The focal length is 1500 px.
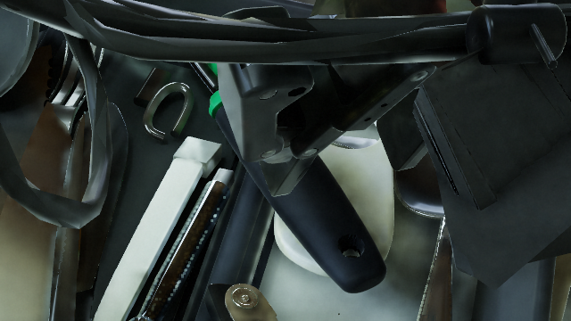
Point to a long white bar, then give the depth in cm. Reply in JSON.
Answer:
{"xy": [159, 231], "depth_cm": 57.9}

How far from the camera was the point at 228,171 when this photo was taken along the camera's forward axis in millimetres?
609

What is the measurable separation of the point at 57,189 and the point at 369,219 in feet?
0.41

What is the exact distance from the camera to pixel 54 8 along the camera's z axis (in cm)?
34.0

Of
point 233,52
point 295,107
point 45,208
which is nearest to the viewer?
point 45,208

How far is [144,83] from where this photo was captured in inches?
25.32

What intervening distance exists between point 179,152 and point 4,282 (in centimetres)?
9.9

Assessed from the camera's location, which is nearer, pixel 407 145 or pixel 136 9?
pixel 136 9

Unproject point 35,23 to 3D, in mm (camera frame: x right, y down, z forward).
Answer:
(-100, -55, 597)

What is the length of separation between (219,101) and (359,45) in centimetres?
27.2

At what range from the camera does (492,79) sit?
0.36 meters

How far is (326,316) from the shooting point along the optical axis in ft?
1.88

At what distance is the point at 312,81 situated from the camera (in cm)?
44.2

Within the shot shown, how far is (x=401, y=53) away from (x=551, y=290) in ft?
0.67

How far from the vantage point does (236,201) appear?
1.978 feet

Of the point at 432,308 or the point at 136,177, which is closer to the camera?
the point at 432,308

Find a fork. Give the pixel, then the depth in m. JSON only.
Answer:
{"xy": [62, 112], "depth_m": 0.615}

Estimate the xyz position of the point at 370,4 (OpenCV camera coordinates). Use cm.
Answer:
(2.4, -4.4, 42.2)

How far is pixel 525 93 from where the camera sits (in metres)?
0.36
